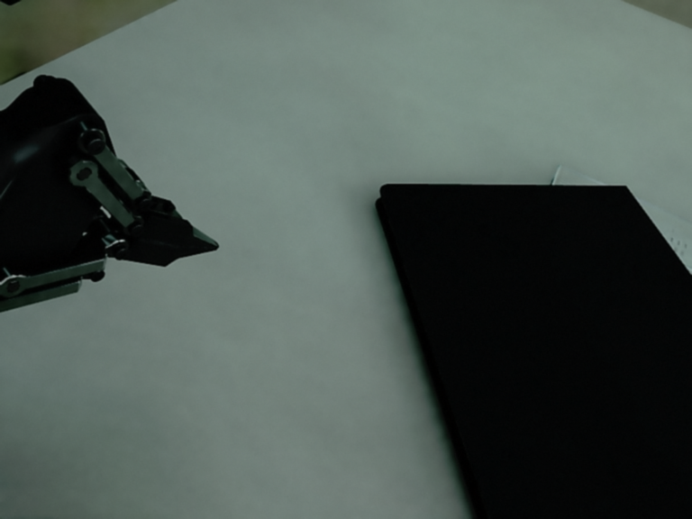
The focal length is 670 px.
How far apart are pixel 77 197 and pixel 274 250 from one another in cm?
25.0

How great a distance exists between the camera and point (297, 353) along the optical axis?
1.413ft

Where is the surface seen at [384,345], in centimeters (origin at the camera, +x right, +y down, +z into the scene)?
(2.6, 5.8, 45.0)

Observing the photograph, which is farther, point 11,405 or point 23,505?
point 11,405

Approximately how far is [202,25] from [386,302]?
40.8cm

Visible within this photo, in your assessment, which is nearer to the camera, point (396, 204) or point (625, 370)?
point (625, 370)

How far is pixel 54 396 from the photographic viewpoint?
14.74 inches

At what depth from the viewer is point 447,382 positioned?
418mm

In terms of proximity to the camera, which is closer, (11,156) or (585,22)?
(11,156)

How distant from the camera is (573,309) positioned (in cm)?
48.0

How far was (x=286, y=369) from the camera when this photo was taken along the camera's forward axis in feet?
1.377

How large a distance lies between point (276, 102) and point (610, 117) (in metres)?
0.386

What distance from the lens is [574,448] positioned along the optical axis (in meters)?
0.397

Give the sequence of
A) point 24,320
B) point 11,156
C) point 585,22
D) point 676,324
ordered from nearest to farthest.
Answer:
point 11,156
point 24,320
point 676,324
point 585,22

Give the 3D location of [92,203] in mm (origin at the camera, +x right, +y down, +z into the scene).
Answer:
(-96, -21, 255)

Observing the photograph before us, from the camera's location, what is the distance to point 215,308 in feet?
1.453

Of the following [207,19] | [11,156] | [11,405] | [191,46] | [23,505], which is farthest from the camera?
[207,19]

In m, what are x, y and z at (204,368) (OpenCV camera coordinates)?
(-0.086, 0.066, 0.408)

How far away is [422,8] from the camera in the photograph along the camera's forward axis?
0.870 metres

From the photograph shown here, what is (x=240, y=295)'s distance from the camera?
1.493 ft

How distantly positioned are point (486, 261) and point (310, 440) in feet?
0.649

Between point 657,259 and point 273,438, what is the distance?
342mm

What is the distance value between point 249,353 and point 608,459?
0.738 ft
